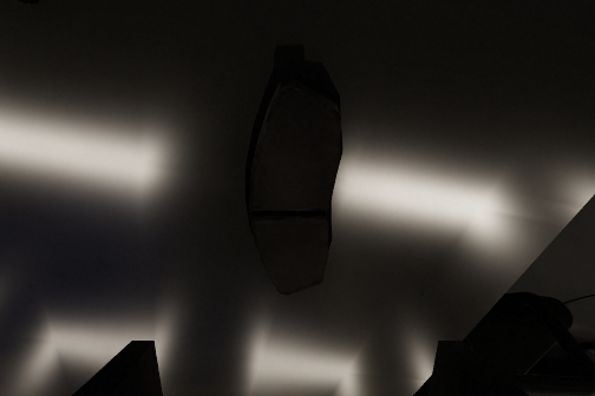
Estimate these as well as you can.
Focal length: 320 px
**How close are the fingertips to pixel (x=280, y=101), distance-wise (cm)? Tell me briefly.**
From the fingertips, the distance to pixel (x=280, y=101) comes to 7.9cm.

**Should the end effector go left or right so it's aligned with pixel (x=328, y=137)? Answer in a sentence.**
With respect to the fingers, pixel (x=328, y=137) is located on the right.

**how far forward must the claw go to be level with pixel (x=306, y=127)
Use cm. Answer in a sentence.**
Ignoring sideways offset, pixel (x=306, y=127) is ahead of the fingertips along the approach axis by 4.1cm.

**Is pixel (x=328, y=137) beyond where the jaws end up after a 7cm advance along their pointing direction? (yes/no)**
No

